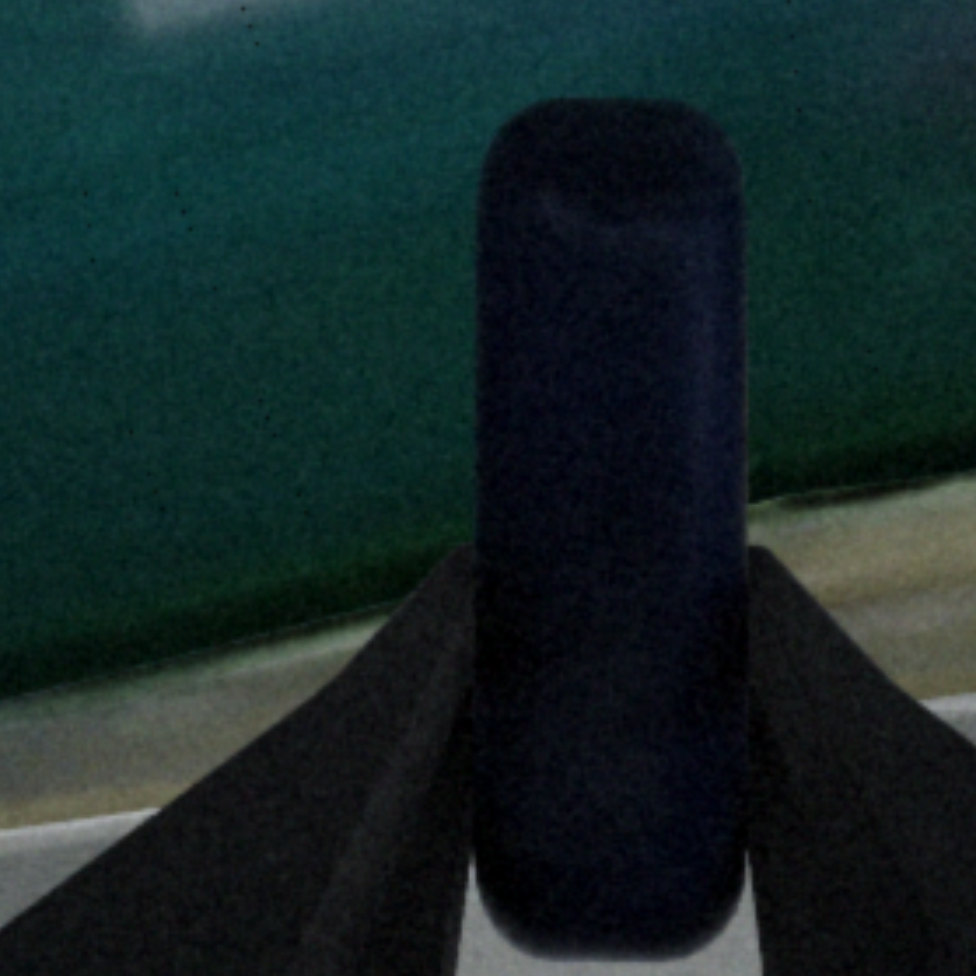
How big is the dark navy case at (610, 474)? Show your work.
Actual size: about 8.3 cm
Opposite edges: (610, 98), (610, 965)
Size in pixels = 965 - 98 = 867 px
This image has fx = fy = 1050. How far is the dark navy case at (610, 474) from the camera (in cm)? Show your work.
Distance from the camera = focal length * actual size / size in pixels = 1050 * 8.3 / 867 = 10.1 cm
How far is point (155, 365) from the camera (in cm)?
19.9
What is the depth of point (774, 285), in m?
0.202
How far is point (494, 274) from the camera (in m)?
0.100
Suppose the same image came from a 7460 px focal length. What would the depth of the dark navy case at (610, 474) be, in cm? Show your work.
Distance from the camera = focal length * actual size / size in pixels = 7460 * 8.3 / 867 = 71.4 cm
